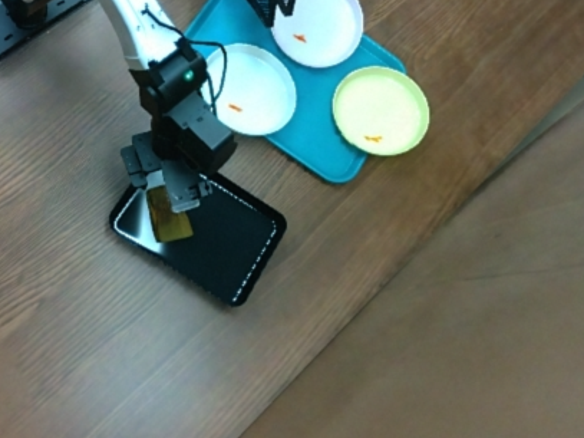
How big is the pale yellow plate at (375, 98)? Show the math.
Real span ~ 18.3 cm
Edge pixels: (332, 110), (429, 110)
Span in pixels = 429 - 332 = 97 px
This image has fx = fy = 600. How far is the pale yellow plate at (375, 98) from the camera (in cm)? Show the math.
Distance from the camera = focal length * real span / span in pixels = 600 * 18.3 / 97 = 113.2 cm
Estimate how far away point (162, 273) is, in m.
1.03
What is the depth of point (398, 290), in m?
1.03
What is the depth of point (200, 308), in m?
1.03
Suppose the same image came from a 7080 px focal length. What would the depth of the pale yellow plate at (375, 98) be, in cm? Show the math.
Distance from the camera = focal length * real span / span in pixels = 7080 * 18.3 / 97 = 1335.7 cm
